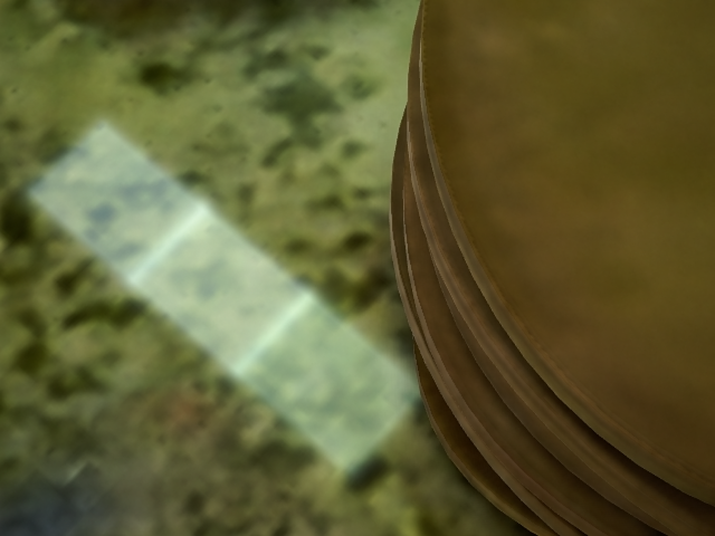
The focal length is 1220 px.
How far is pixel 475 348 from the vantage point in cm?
23.3

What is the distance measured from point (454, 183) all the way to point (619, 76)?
0.037 metres

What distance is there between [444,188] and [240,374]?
0.293ft

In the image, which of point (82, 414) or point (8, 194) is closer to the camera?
point (82, 414)

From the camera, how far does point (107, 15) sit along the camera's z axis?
323 millimetres

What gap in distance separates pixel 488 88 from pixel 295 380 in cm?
9.5

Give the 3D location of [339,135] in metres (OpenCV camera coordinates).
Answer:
(-0.005, -0.034, 0.308)

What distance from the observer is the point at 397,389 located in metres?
0.283

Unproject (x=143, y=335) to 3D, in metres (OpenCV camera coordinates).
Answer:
(-0.051, 0.016, 0.289)

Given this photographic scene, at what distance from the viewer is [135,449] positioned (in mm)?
278

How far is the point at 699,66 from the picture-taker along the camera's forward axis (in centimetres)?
22.1

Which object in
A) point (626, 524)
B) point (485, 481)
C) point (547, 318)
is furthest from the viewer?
point (485, 481)

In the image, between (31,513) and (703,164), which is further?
(31,513)

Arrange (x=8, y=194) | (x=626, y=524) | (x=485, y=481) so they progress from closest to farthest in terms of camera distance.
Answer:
(x=626, y=524)
(x=485, y=481)
(x=8, y=194)

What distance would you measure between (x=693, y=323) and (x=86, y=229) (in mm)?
157

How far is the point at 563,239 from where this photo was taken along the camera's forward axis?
20.9cm

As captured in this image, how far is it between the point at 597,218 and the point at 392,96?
0.113m

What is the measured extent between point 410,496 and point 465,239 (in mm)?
83

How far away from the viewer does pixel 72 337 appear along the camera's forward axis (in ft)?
0.947

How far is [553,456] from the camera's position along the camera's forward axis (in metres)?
0.230

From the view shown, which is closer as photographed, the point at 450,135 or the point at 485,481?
the point at 450,135

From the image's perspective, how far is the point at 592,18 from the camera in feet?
0.739

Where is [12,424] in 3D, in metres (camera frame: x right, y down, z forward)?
(-0.080, 0.036, 0.281)
